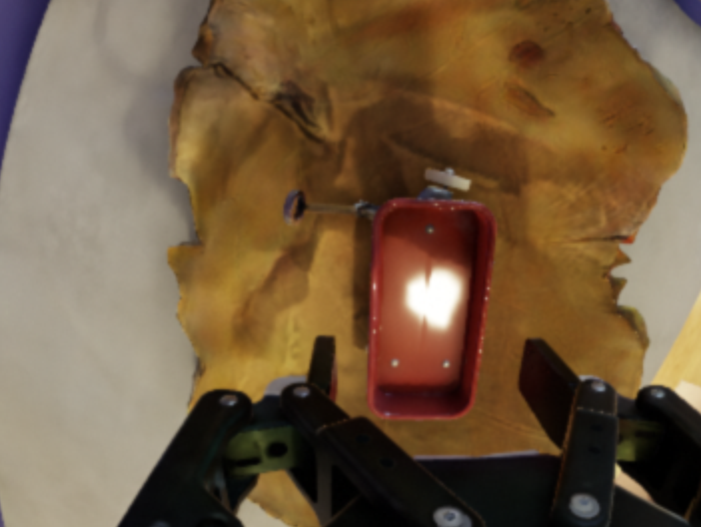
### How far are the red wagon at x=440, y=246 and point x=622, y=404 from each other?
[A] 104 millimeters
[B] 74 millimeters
[A]

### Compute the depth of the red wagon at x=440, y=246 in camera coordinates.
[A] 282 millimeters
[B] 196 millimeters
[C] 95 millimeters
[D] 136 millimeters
[B]

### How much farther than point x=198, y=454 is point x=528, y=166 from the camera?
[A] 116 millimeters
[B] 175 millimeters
[A]

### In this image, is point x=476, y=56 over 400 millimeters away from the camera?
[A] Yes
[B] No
[B]

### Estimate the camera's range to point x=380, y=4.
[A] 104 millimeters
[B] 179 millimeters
[B]

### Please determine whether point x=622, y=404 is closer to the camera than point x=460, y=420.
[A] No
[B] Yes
[B]

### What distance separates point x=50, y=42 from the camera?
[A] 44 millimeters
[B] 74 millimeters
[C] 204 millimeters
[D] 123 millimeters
[C]

